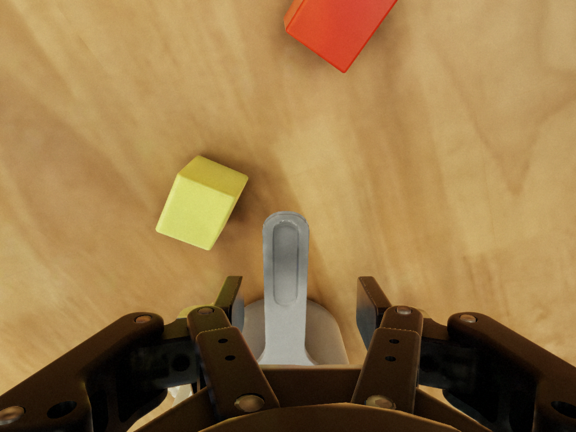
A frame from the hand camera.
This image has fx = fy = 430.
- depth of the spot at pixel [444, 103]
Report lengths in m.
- 0.206 metres
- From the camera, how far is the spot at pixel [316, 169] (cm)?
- 22.4 centimetres
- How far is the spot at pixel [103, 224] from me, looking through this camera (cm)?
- 23.9 centimetres
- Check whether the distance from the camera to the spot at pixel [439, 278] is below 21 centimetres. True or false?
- False
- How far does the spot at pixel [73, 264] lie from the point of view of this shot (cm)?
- 25.3 centimetres
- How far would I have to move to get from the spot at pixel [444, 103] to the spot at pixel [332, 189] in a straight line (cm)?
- 6.9 centimetres
